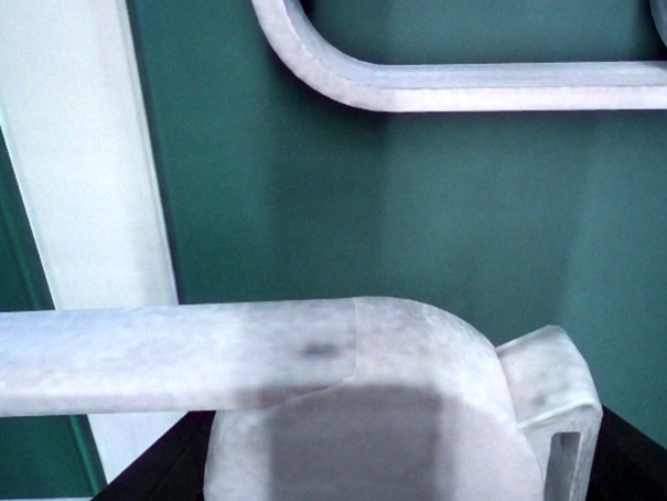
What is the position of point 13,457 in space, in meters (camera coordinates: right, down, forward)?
(-0.119, 0.077, 0.229)

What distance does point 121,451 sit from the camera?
0.209 metres

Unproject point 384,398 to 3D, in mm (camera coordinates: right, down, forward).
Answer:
(7, 20, 84)

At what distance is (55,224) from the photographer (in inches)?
6.53

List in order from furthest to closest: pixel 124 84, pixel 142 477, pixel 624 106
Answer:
pixel 124 84 → pixel 624 106 → pixel 142 477

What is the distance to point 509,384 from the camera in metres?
0.093

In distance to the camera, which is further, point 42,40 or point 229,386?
point 42,40

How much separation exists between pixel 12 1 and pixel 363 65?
0.080 meters

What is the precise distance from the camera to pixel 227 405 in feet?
0.280

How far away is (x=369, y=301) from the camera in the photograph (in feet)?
0.321

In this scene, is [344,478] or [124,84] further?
[124,84]

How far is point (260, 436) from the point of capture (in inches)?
3.45

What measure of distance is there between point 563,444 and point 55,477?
0.676 ft

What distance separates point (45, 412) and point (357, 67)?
0.294ft

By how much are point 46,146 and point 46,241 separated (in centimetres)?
2.8

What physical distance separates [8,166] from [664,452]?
169 millimetres

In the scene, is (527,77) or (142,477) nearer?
(142,477)

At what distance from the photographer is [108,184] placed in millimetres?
159

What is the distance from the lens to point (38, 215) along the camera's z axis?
165 millimetres

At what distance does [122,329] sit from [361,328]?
0.121ft

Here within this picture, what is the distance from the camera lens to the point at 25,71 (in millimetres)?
145

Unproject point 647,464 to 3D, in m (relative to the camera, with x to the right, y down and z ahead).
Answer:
(0.039, 0.027, 0.076)

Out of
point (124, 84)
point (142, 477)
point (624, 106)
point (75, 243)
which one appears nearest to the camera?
point (142, 477)
